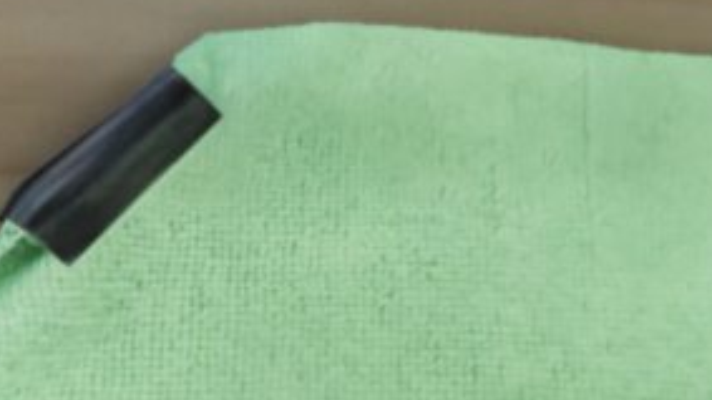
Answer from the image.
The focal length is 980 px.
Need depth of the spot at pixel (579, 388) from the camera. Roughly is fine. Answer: 22 cm
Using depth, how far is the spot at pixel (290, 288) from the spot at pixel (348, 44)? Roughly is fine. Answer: 6 cm
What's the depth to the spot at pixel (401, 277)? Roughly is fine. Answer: 22 cm
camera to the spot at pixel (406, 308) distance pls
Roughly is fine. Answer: 22 cm
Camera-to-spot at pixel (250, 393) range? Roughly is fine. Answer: 21 cm
